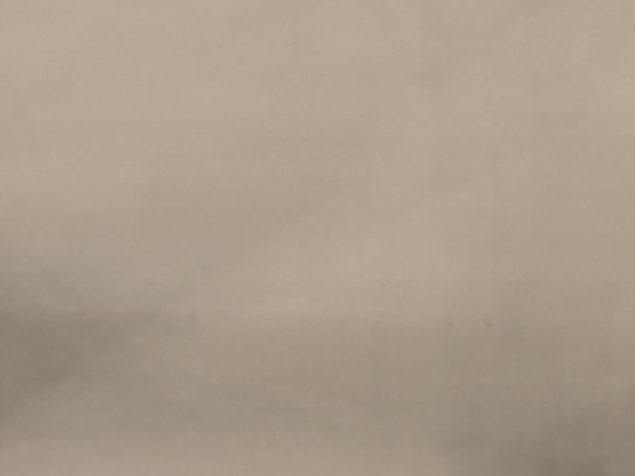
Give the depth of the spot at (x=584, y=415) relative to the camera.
7.8 cm

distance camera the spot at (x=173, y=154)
7.3 cm

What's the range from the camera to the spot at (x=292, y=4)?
7.0 cm

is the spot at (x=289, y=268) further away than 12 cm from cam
No

